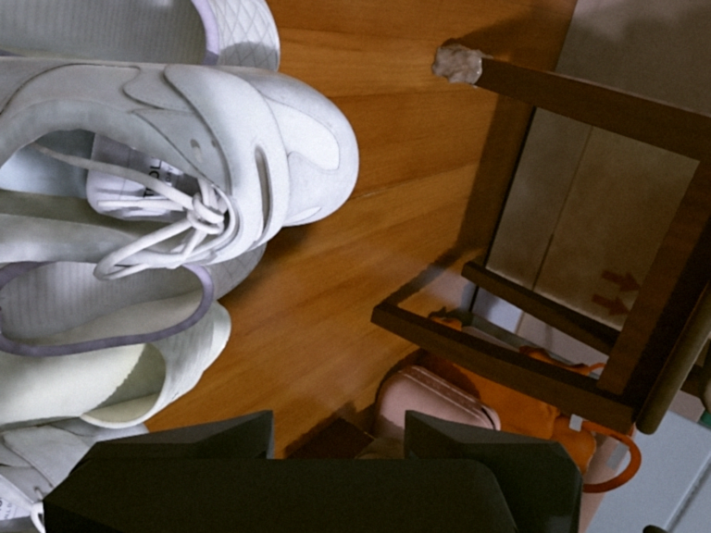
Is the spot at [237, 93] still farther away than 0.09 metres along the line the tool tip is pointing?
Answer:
Yes.
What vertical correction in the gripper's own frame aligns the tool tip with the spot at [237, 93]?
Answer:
Up: 0.112 metres.
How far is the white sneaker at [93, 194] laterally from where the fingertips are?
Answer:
Left: 0.131 metres.
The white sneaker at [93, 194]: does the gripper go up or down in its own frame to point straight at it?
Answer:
Up.
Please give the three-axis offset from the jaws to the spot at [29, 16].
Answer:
Left: 0.171 metres / up: 0.154 metres / forward: 0.170 metres.
